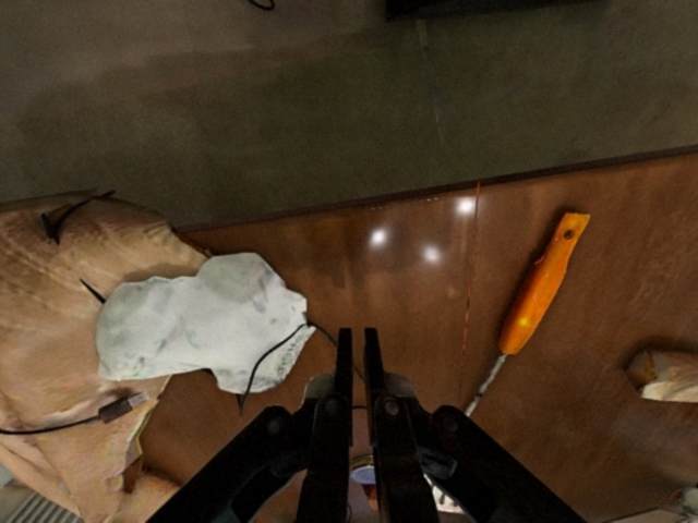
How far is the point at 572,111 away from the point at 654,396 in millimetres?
960

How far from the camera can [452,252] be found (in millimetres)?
151

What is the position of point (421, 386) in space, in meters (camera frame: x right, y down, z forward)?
(0.065, 0.112, 0.212)

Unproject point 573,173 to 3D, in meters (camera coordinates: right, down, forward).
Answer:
(0.123, -0.048, 0.129)

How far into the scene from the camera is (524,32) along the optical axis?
67.4cm

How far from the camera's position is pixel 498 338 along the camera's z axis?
7.23 inches

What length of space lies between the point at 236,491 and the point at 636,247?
0.780 ft

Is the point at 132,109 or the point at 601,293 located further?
the point at 132,109

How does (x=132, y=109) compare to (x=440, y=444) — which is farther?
(x=132, y=109)

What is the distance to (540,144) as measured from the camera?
2.635ft

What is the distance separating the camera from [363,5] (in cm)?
65.7

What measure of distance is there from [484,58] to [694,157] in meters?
0.831

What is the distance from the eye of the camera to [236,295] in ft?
0.516

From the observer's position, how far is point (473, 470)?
0.226 feet

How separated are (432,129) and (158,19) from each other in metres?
0.876

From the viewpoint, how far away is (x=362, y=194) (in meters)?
0.895

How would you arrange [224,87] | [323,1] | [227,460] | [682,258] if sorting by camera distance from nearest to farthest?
[227,460] < [682,258] < [323,1] < [224,87]

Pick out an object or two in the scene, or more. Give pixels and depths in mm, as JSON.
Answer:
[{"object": "black cable", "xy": [118, 406], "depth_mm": 201}, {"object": "small tan block", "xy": [682, 384], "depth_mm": 163}]
